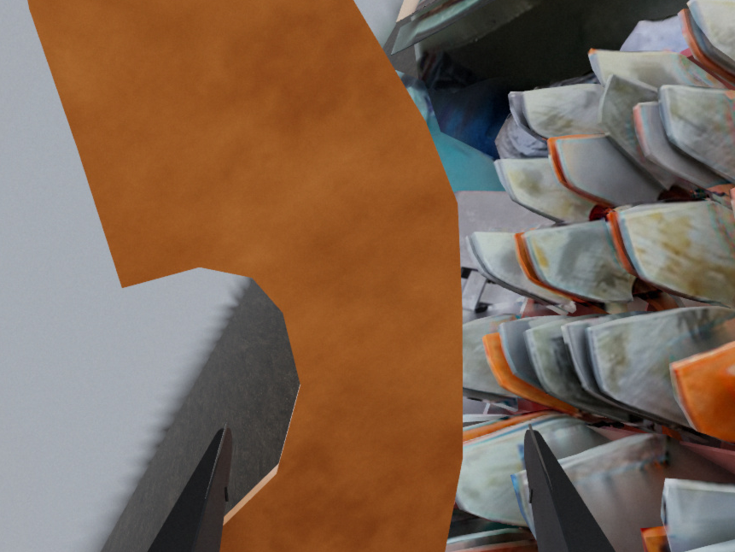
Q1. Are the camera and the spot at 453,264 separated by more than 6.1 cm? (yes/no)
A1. Yes

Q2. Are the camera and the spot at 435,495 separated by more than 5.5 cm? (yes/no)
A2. Yes

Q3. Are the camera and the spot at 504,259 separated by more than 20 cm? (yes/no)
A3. Yes

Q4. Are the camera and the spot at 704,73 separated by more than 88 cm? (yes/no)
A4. No

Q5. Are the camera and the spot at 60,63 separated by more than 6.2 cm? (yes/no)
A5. Yes

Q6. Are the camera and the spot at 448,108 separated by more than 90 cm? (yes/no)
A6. Yes

